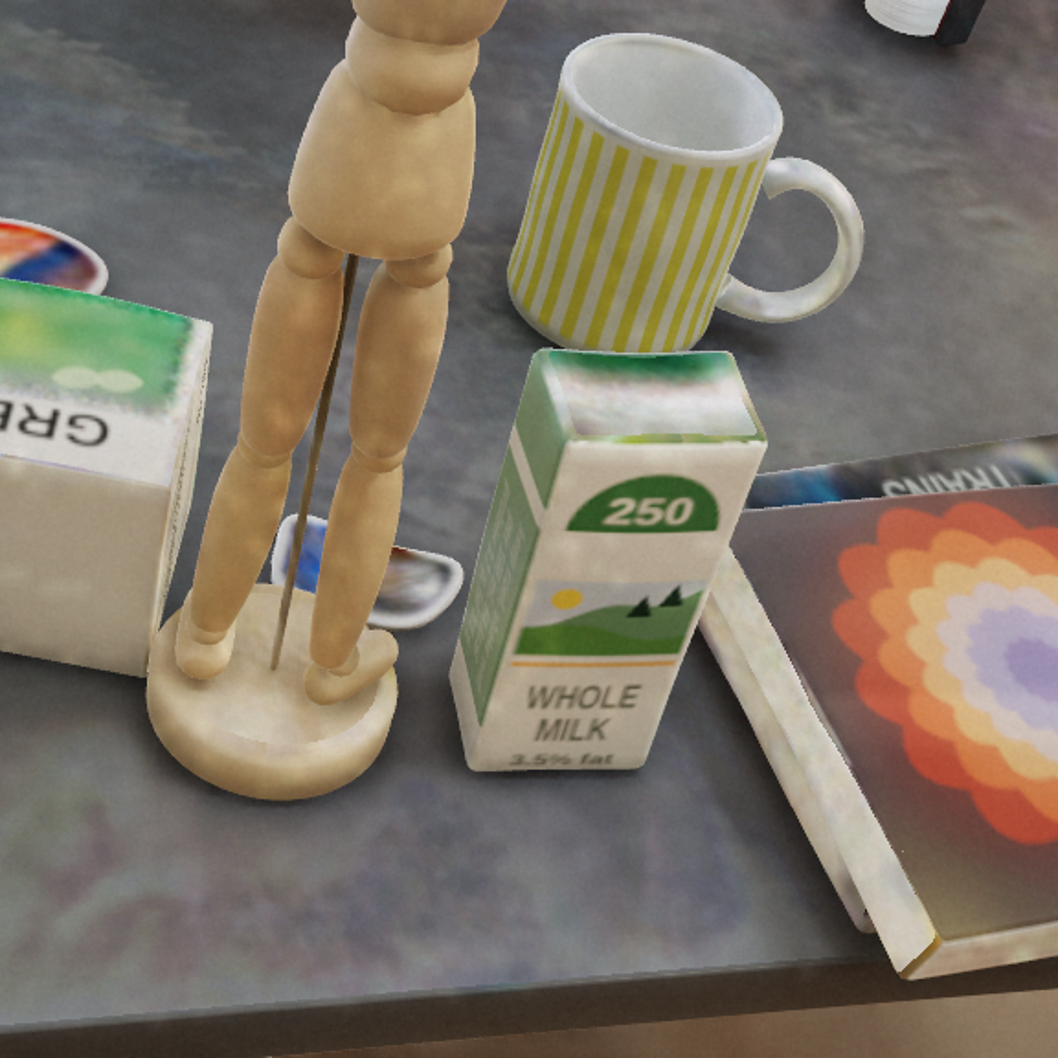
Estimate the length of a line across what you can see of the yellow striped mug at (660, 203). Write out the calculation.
Physical size ≈ 12.2 cm
Edges: (534, 169), (861, 259)
Apparent size = √((861 - 534)² + (259 - 169)²) = 339 px
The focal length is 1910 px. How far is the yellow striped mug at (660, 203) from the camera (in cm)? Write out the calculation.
Depth = focal length × physical size / apparent size = 1910 × 12.2 / 339 = 68.7 cm
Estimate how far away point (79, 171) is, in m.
0.728
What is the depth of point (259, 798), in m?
0.528
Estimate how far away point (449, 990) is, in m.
0.498
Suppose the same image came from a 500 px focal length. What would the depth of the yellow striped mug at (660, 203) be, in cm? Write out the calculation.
Depth = focal length × physical size / apparent size = 500 × 12.2 / 339 = 18.0 cm
